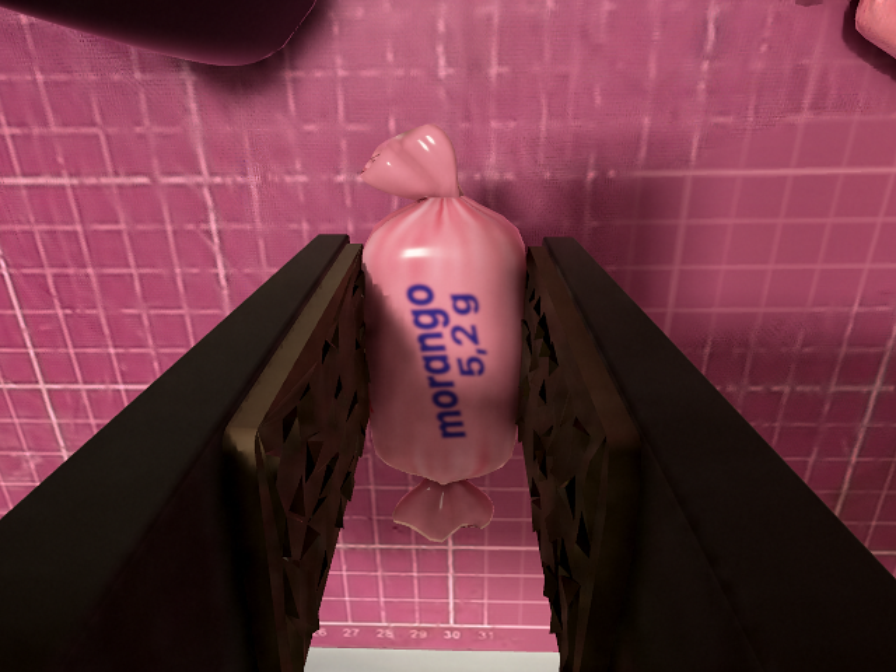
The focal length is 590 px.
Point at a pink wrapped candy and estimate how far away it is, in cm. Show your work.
Pixel: (466, 422)
Endpoints: (365, 333), (522, 331)
Size in pixels = sqrt((522 - 365)**2 + (333 - 331)**2) = 157 px
True size ~ 1.9 cm
Depth = focal length * true size / size in pixels = 590 * 1.9 / 157 = 7.1 cm
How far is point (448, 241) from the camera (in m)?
0.07
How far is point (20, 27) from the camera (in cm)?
11.5
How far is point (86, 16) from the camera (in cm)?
7.7
